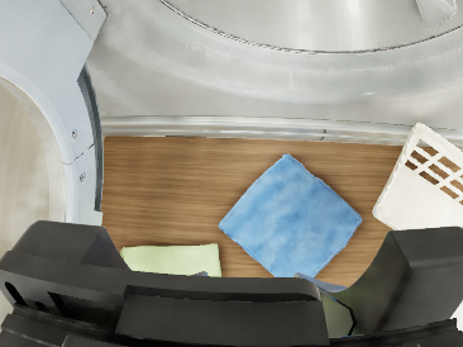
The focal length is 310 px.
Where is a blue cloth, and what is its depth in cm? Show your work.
Pixel: (277, 210)
Edge pixels: (250, 186), (331, 258)
Size in the image = sqrt((331 - 250)**2 + (258 - 186)**2) = 108 px
Physical size ~ 10.6 cm
Depth = focal length * physical size / size in the image = 310 * 10.6 / 108 = 30.4 cm
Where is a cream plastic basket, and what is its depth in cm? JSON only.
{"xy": [420, 196], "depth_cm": 30.1}
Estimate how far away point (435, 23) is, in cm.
18.1
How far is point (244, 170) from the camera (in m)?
0.31
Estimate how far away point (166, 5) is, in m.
0.17
